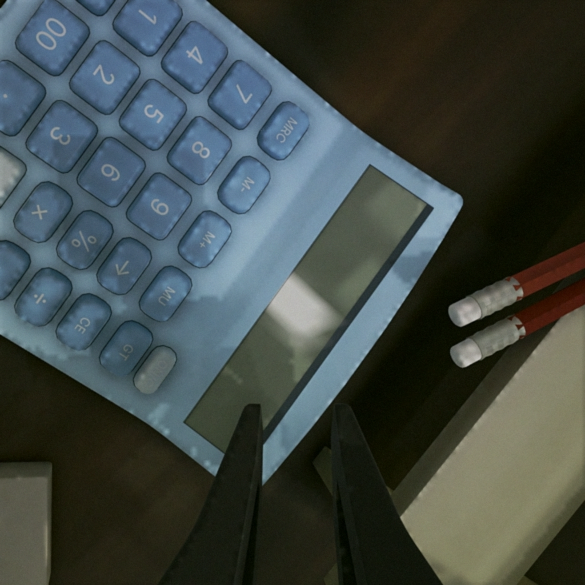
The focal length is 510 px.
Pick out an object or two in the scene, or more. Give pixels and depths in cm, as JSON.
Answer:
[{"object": "red pencil", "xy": [534, 276], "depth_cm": 14.9}]

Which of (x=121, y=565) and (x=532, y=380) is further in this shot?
(x=121, y=565)

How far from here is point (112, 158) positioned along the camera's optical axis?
156 mm

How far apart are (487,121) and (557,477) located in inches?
5.61

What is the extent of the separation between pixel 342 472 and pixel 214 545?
0.089 ft

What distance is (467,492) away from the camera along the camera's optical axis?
173mm

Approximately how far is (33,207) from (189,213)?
0.152 feet

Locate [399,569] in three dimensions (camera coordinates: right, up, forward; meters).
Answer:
(0.015, -0.039, 0.072)

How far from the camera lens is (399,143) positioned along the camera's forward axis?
20.3cm

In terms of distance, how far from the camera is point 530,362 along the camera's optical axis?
0.166 meters

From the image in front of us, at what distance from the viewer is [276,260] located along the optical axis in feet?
0.573

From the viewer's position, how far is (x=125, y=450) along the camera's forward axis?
19.5cm

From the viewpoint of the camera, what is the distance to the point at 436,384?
0.766 ft

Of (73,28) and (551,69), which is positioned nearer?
(73,28)

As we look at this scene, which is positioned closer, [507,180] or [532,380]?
[532,380]

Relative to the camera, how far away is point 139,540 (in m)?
0.205

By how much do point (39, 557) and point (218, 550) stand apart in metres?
0.146

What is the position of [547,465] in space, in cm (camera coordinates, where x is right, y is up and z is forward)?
(9.1, -6.2, 18.2)
